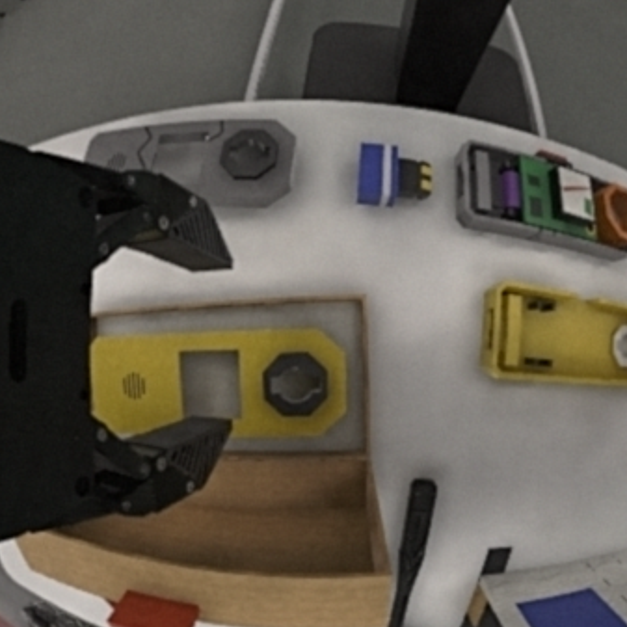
Forward distance along the gripper's axis, fingertips to the battery? Roughly is fine.
=> 0.05 m
how much do we translate the arm in the plane at right angles to the fingers to target the battery
Roughly is fine.
=> Right: 0.10 m; up: 0.12 m
how do i move the hand so it points straight at the cover located at (142, 387), left/right and up/down
Roughly is fine.
=> Left: 0.07 m; down: 0.03 m
Tell me the along-axis distance from the gripper's tips to the black hammer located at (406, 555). Roughly is fine.
=> 0.06 m
If I wanted my jaws lined up with pixel (618, 343), how far would I slide sideways? Roughly is fine.
=> Right: 0.32 m
Is my hand nearer to pixel (421, 618) or to pixel (462, 467)?
=> Pixel (462, 467)
